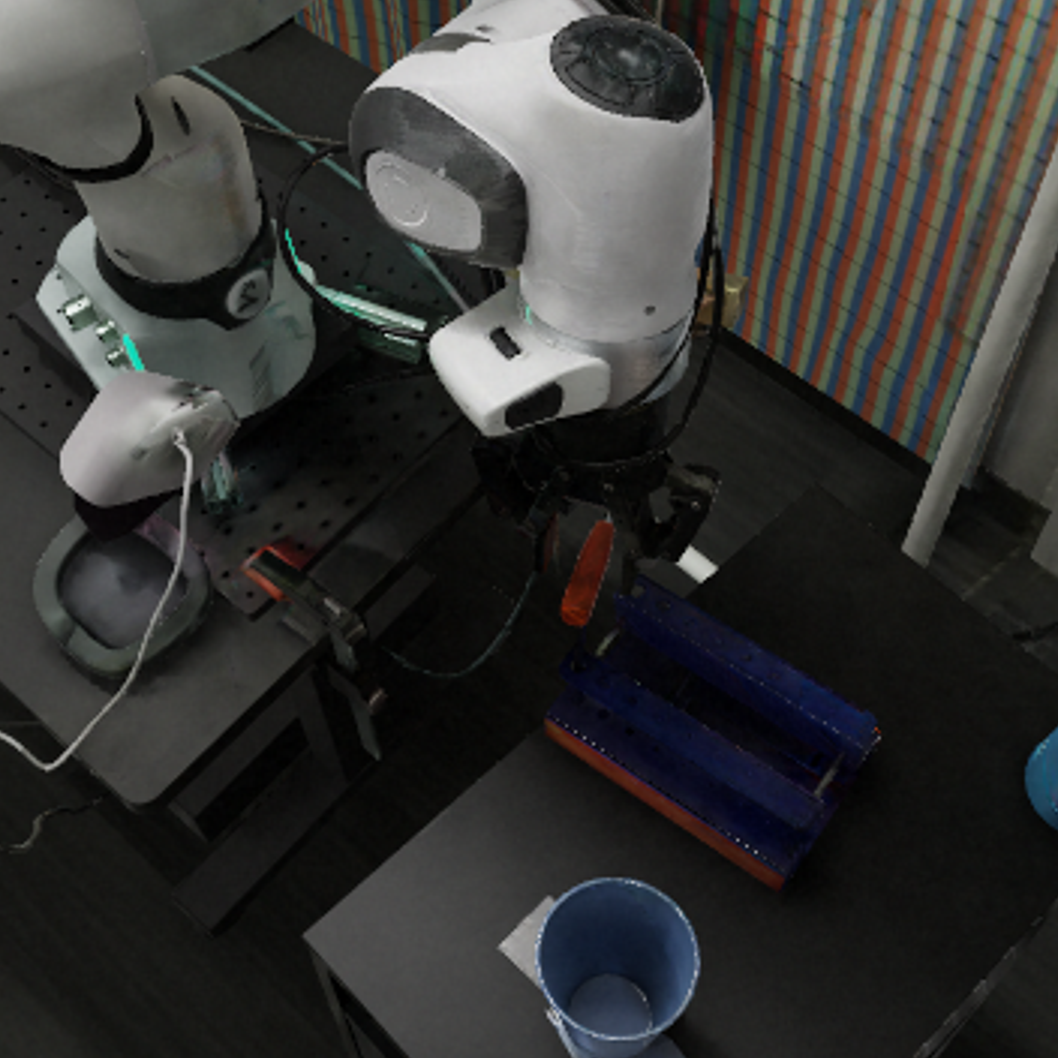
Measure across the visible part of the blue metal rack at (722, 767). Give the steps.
Physical span: about 12.9 cm
Edges: (652, 806), (760, 644)
Span in pixels = sqrt((760 - 652)^2 + (806 - 644)^2) = 195 px
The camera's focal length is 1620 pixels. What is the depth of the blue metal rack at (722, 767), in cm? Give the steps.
Depth = focal length * physical span / span in pixels = 1620 * 12.9 / 195 = 107.2 cm
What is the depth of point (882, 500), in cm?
234.1
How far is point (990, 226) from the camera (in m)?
1.854
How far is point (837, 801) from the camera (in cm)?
107.6
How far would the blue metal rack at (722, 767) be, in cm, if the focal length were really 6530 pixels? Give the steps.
Depth = focal length * physical span / span in pixels = 6530 * 12.9 / 195 = 432.0 cm
